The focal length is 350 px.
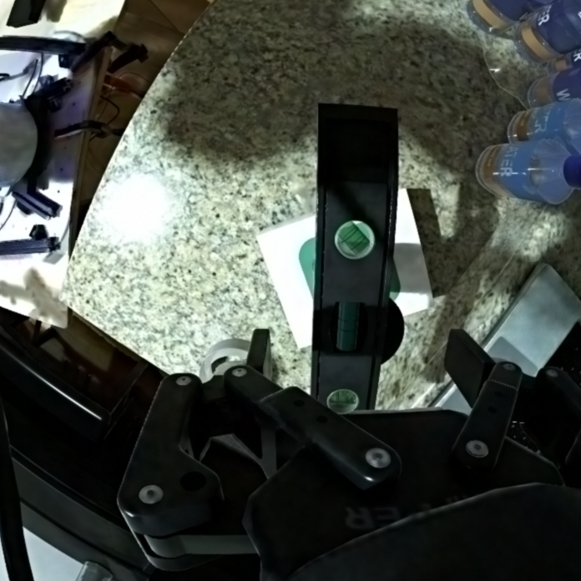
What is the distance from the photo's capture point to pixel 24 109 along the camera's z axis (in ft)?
1.368

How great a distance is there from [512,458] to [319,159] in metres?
0.141

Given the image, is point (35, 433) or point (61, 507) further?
point (35, 433)

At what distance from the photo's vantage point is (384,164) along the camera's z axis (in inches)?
6.22

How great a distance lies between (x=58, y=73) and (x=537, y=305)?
2.646 ft

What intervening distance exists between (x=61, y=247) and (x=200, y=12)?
27.11 inches

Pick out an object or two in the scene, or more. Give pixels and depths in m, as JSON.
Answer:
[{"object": "blue capped water bottle", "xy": [541, 170], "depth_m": 0.251}, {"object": "black spirit level", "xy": [352, 195], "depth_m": 0.158}, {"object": "piano bench", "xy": [39, 399], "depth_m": 0.996}]

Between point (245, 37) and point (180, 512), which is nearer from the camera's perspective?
point (180, 512)

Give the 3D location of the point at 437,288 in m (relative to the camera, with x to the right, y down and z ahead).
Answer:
(0.195, -0.005, 0.431)

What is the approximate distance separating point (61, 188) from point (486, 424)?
2.205 feet

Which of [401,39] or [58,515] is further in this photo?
[58,515]

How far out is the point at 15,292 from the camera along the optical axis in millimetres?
582

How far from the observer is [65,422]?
1019mm

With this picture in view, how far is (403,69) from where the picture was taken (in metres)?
0.352

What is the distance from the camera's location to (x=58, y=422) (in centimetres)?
102.2

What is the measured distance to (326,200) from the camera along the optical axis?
0.159 metres

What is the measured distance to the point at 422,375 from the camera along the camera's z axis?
362 millimetres

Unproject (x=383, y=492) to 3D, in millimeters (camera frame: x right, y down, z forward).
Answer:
(20, 43, 64)
